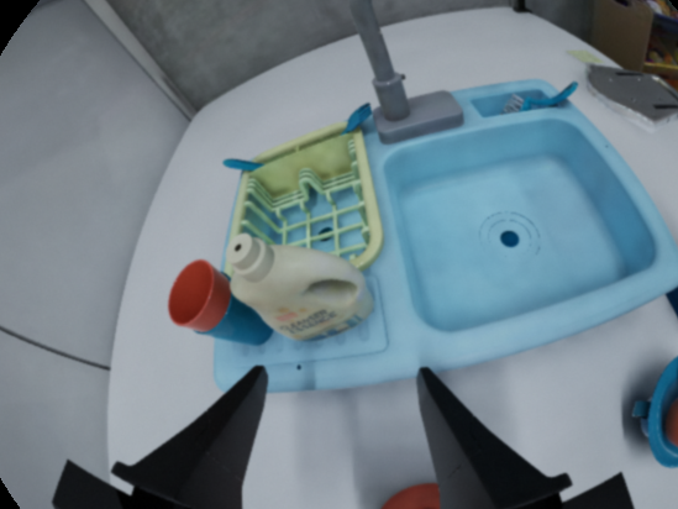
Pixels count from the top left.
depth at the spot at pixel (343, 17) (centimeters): 66.8
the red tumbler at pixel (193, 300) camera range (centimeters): 16.7
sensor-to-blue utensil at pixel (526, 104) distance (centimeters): 21.0
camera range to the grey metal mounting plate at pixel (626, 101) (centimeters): 24.2
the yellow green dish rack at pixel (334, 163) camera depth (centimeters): 29.4
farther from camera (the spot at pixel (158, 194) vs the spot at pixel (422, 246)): spot at pixel (158, 194)
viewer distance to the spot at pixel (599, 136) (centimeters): 16.6
